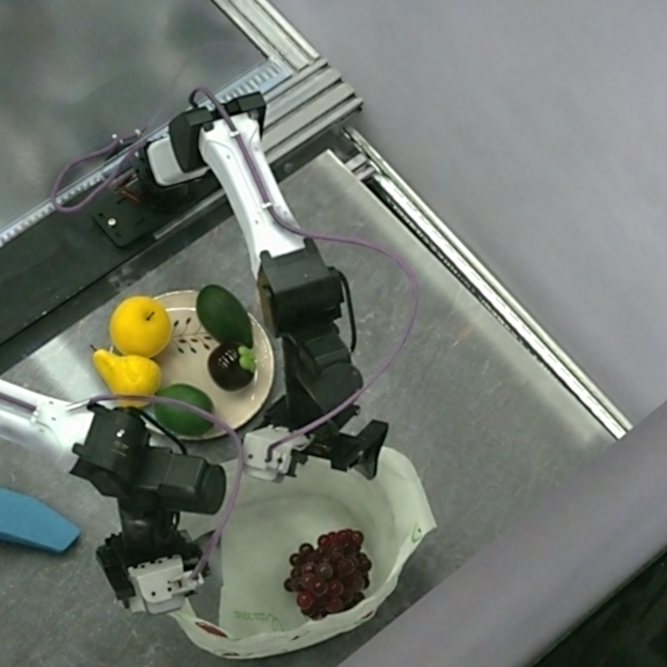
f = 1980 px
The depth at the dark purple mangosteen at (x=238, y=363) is 2.5 m.
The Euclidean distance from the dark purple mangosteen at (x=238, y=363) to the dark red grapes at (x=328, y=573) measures 0.3 m.
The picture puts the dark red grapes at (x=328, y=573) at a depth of 2.3 m.
